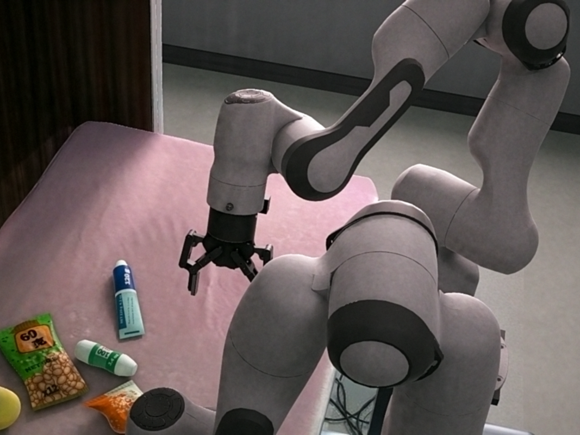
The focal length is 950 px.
From the lens, the snack bag seen at column 41, row 353 is about 1.68 m away.
From where the picture was taken, the surface at column 519, row 92 is about 1.48 m away.
Compared with the white bottle seen at column 118, row 360, the surface at column 148, row 152 is farther from the lens by 0.49 m.
The toothpaste tube seen at column 128, row 312 sits 1.79 m from the camera.
The depth of the surface at column 113, row 147 exceeds that of the surface at column 436, row 356 by 1.22 m.
In terms of distance to the camera, between the surface at column 148, row 141 and the surface at column 392, row 123 the larger belongs to the surface at column 148, row 141.
A straight line from the snack bag seen at column 41, row 353 to the toothpaste tube seen at column 128, row 312 would be 0.18 m long.
